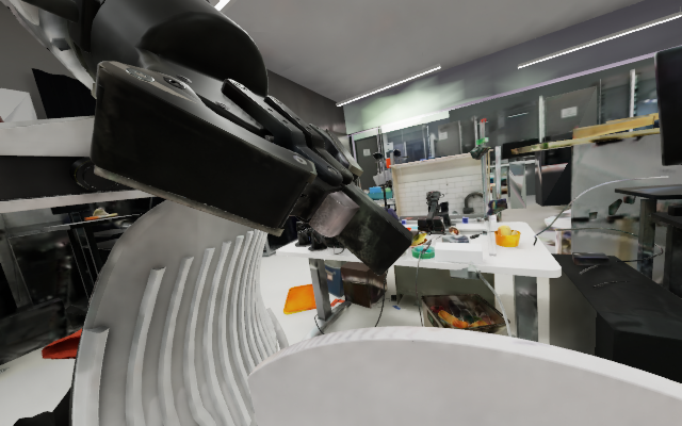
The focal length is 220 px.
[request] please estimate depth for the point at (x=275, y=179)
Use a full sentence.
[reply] The camera sees the point at (x=275, y=179) at a depth of 0.072 m.
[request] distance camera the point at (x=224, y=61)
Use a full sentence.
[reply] The distance from the camera to the point at (x=224, y=61) comes out to 0.109 m.
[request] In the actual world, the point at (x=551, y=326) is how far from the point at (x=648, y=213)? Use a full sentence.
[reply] The distance from the point at (x=551, y=326) to the point at (x=648, y=213) is 0.613 m.
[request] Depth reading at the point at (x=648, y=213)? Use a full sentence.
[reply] The camera sees the point at (x=648, y=213) at a depth of 0.877 m.
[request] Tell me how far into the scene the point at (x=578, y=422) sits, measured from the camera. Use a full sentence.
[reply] The point at (x=578, y=422) lies at roughly 0.082 m from the camera.
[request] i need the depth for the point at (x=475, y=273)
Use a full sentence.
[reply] The point at (x=475, y=273) has a depth from the camera of 0.707 m.
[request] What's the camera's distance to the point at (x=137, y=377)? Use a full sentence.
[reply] The distance between the lens and the point at (x=137, y=377) is 0.247 m.
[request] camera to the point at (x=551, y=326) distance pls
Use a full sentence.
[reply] The distance from the camera to the point at (x=551, y=326) comes out to 1.057 m.
